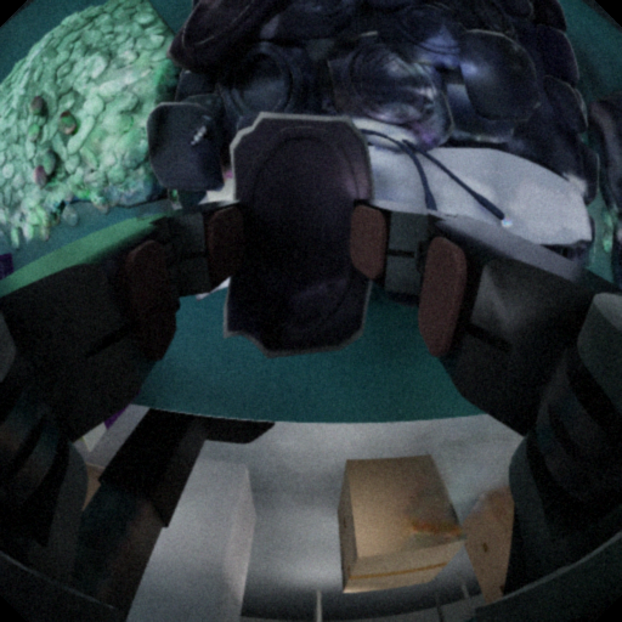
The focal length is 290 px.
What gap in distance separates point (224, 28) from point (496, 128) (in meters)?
0.252

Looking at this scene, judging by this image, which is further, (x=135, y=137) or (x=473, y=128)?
(x=135, y=137)

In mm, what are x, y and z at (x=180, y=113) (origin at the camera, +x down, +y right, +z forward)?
(-152, -101, 172)

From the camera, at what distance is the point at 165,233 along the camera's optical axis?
9.0 cm

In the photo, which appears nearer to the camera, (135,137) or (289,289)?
(289,289)

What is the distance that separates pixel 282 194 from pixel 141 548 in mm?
633

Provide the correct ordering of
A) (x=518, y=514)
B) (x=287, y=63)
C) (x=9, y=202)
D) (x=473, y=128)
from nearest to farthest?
1. (x=518, y=514)
2. (x=287, y=63)
3. (x=473, y=128)
4. (x=9, y=202)

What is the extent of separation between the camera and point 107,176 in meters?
0.312

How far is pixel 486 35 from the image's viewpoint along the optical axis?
131 millimetres

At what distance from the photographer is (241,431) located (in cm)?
100.0

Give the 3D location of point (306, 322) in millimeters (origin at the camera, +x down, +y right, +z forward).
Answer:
(6, -2, 149)

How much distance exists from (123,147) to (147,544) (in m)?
0.686

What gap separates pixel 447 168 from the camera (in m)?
0.191

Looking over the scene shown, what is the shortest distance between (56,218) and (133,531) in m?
0.563

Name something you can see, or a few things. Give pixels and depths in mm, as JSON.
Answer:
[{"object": "dark blue cable", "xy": [504, 219], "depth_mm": 196}]

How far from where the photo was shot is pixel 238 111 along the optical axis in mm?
191

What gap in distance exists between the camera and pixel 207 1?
128 millimetres

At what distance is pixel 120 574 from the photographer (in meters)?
0.267
